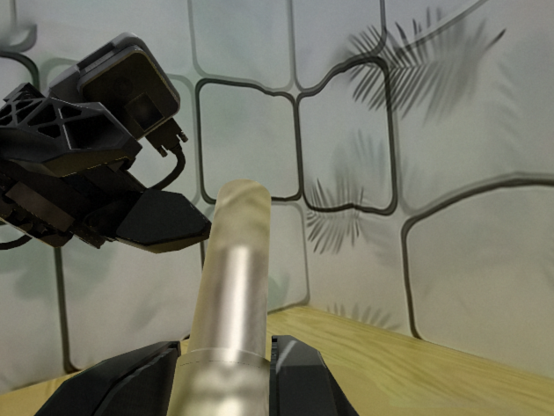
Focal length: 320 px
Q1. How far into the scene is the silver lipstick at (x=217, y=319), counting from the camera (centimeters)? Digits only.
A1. 6.9

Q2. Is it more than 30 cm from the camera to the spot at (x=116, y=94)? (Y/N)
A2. N

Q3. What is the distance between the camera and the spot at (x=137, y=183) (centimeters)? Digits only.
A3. 18.6

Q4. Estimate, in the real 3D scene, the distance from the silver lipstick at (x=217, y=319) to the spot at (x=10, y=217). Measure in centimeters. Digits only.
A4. 12.5

